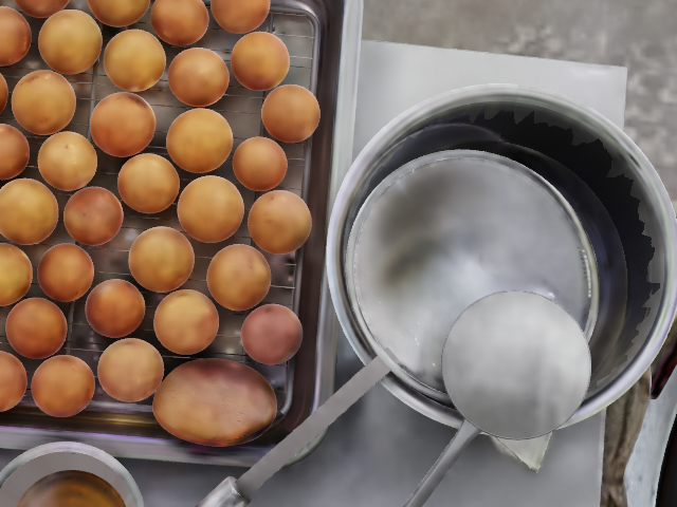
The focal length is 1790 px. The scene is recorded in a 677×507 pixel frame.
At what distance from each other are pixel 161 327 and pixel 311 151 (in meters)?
0.157

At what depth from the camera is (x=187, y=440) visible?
3.481 ft

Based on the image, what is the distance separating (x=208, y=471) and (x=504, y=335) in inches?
8.36

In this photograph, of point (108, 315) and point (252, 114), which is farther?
point (252, 114)

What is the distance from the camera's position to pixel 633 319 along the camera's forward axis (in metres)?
1.098

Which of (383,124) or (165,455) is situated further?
(383,124)

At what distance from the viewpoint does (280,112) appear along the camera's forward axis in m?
1.099

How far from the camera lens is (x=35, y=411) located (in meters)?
1.100

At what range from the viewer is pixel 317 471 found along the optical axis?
111.0 centimetres

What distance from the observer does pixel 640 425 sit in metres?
1.190

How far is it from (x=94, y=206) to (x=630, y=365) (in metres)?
0.333

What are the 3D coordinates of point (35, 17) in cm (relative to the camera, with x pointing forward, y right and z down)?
(112.3, -19.0, -14.8)

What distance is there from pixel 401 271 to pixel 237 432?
5.33 inches

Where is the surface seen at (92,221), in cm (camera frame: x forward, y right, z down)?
(108.1, -14.8, -1.9)

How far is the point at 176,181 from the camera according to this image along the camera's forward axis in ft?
3.597

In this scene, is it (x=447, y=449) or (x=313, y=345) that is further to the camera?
(x=313, y=345)

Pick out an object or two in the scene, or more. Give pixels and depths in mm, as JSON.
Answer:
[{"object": "fried food", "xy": [244, 407], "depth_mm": 1063}, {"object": "wire rack", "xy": [273, 11], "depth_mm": 1149}, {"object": "ladle", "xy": [496, 367], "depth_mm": 1019}, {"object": "fried ball", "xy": [234, 264], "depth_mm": 1076}]

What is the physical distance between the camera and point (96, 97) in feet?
3.739
